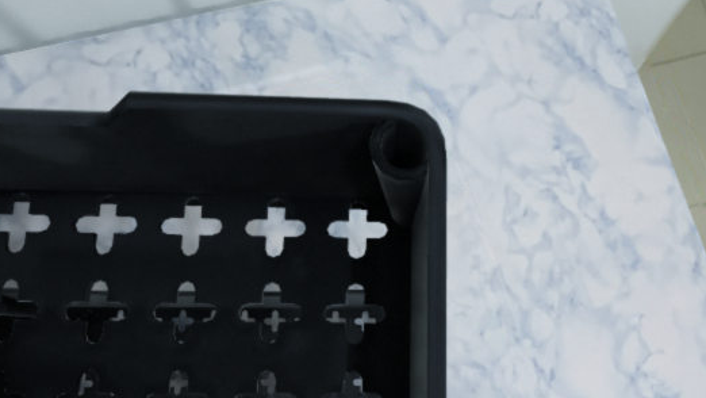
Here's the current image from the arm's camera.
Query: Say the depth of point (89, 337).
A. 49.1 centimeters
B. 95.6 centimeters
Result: A
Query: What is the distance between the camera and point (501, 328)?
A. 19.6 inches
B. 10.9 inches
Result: A
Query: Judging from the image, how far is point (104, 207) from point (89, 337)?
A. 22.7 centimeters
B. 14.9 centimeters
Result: B
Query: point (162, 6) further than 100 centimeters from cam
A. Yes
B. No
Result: B
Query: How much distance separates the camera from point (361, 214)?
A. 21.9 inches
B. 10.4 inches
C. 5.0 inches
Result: A
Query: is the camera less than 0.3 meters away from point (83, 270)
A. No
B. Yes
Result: B
